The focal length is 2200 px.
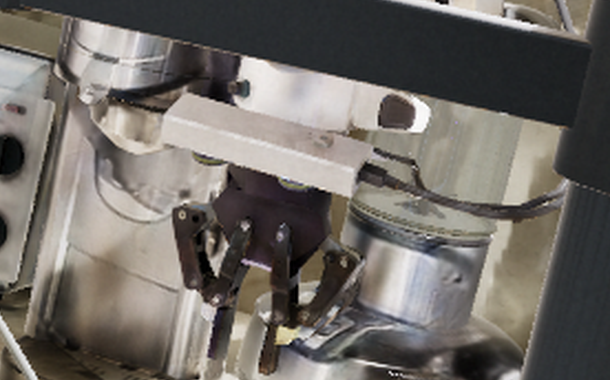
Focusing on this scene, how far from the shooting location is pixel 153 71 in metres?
1.607

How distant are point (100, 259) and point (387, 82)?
1168 millimetres

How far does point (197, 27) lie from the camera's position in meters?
0.595

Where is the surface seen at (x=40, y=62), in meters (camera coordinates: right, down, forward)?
(-0.223, -0.108, 1.857)

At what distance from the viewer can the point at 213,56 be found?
161.6 cm

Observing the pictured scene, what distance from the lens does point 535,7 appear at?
1957mm

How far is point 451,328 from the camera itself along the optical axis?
6.041 feet

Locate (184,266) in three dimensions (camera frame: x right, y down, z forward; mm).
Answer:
(-83, 53, 1517)

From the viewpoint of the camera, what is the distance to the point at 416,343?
180.2 centimetres

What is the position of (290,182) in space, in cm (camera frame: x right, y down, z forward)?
(-0.9, -0.5, 141.0)

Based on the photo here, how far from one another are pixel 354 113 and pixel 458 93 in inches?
34.29

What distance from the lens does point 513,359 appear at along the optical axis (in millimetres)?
1860

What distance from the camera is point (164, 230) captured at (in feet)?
5.683

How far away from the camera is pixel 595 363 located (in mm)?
598
